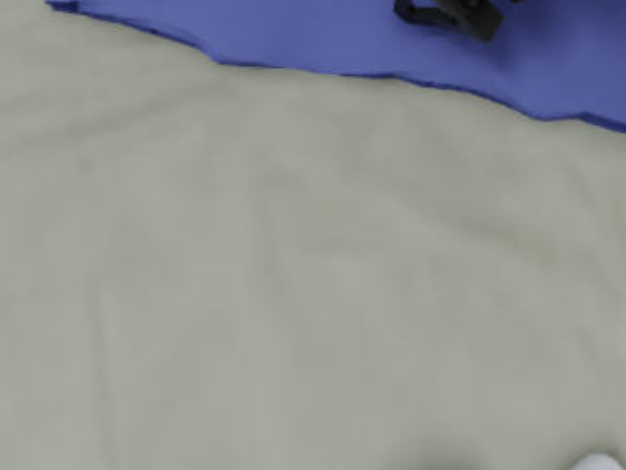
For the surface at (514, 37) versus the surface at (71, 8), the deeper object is the surface at (71, 8).
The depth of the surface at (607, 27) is 35.7 centimetres.
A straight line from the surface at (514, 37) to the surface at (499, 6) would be 2.7 centimetres long.
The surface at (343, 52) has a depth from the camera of 39.1 centimetres.
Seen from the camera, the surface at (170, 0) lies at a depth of 42.2 centimetres.
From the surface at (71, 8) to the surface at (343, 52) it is 19.3 centimetres.
